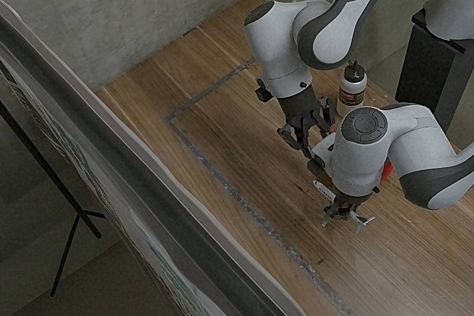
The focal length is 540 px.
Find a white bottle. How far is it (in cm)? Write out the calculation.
Location: (354, 97)
Endpoints: (338, 93), (364, 96)
Size in pixels = √((364 - 338)² + (96 - 93)²) = 26 px
Real size ≈ 6.1 cm
Depth = focal length × real size / size in pixels = 540 × 6.1 / 26 = 126.7 cm
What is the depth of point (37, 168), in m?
1.661
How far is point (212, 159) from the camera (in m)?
1.372
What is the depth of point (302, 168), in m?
1.312
